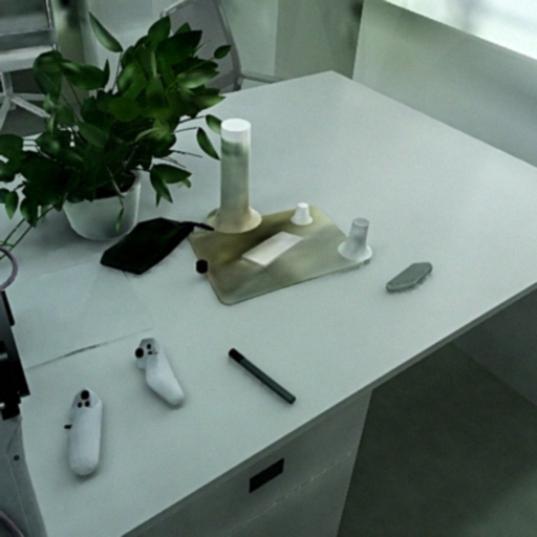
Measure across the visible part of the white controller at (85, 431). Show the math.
True size ~ 4.4 cm
Edge pixels: (70, 430), (100, 432)
Size in the image = sqrt((100 - 70)**2 + (432 - 430)**2) = 30 px
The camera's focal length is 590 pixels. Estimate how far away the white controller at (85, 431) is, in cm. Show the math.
Distance = focal length * true size / size in the image = 590 * 4.4 / 30 = 86.5 cm
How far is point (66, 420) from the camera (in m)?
0.935
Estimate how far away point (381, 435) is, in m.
1.849
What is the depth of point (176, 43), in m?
1.260
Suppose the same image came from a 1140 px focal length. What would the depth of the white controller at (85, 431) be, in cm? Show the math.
Distance = focal length * true size / size in the image = 1140 * 4.4 / 30 = 167.2 cm
